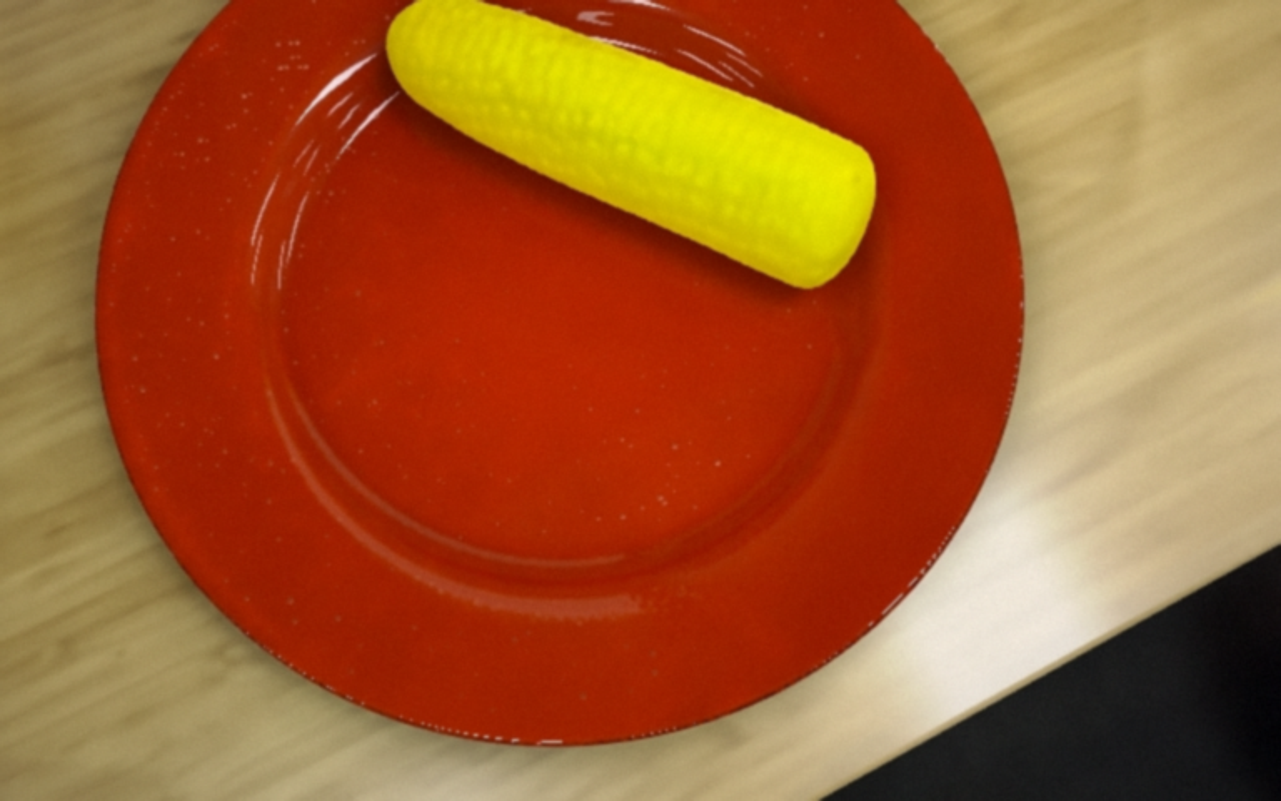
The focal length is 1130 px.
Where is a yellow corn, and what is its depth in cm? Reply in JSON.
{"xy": [811, 224], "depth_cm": 30.0}
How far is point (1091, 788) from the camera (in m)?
1.091
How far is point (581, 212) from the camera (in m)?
0.341
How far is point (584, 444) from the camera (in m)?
0.323
